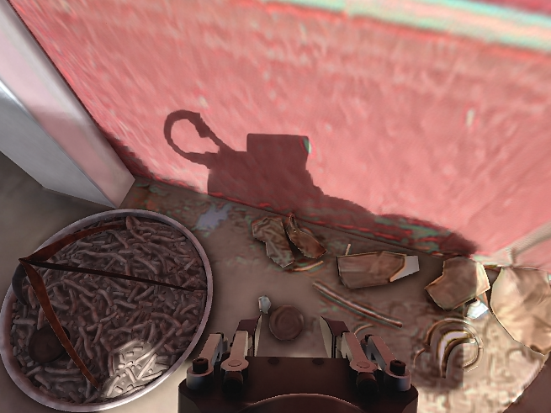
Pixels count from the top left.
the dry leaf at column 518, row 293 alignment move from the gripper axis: 19.1cm right, 1.6cm up
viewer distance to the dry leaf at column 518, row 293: 24.5cm
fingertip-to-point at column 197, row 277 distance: 8.7cm
